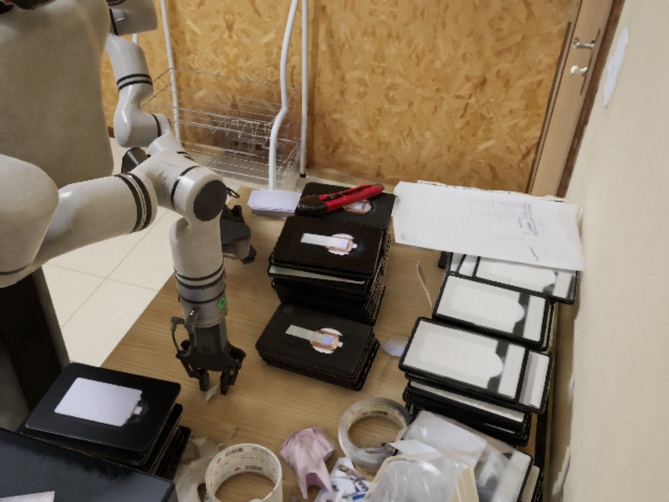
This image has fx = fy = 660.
Range to the clear plastic bag @ (x=427, y=471)?

28.0 inches

camera to the spot at (x=17, y=383) distance pls

44.5 inches

Determine the distance from the pink cloth @ (x=307, y=457) to the utility knife @ (x=348, y=199).

17.2 inches

